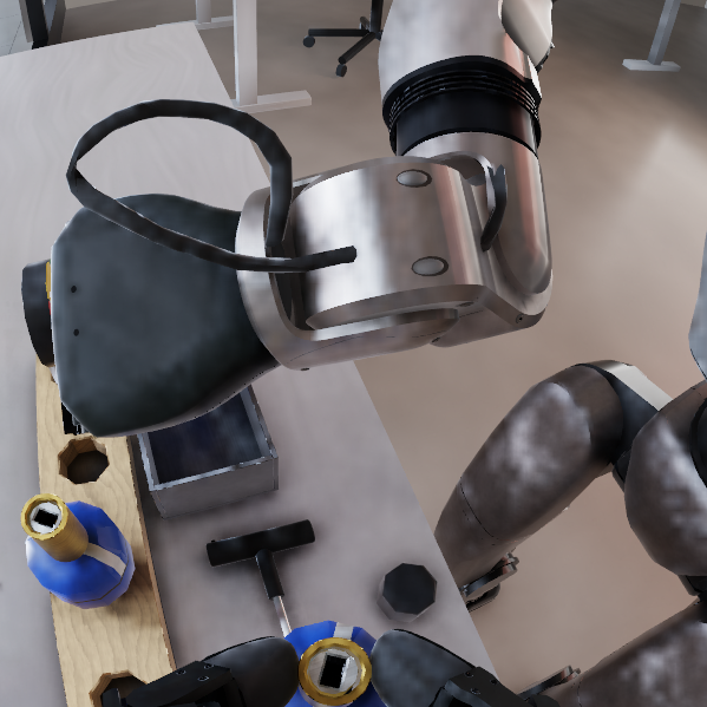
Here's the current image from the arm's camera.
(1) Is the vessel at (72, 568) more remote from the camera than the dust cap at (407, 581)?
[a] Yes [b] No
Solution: [b] No
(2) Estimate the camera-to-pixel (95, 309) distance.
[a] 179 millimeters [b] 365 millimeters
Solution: [a] 179 millimeters
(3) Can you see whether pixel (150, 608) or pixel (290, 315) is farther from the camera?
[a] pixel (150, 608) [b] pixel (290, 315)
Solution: [a] pixel (150, 608)
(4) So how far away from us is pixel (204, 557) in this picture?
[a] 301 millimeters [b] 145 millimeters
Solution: [a] 301 millimeters
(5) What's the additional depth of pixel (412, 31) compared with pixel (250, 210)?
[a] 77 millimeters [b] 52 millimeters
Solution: [b] 52 millimeters
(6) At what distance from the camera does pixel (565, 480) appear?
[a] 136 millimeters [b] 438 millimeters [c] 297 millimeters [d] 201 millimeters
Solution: [b] 438 millimeters
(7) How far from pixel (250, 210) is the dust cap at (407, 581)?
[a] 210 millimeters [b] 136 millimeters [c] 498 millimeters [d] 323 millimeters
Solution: [a] 210 millimeters
